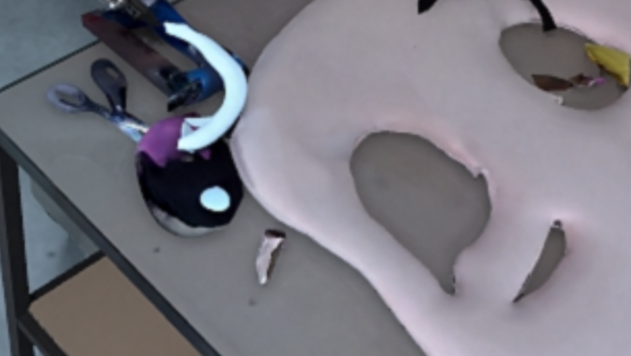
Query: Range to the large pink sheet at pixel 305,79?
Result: Somewhere near 159 cm.
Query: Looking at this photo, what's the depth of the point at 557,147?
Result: The point at 557,147 sits about 158 cm away.
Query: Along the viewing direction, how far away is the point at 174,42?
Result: It's 161 cm away.
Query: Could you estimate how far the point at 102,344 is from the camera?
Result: About 187 cm from the camera.
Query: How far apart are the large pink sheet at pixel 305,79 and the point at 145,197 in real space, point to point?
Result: approx 31 cm
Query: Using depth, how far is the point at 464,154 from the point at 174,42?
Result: I'd say 45 cm.
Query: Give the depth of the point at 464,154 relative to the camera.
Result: Estimated at 155 cm.
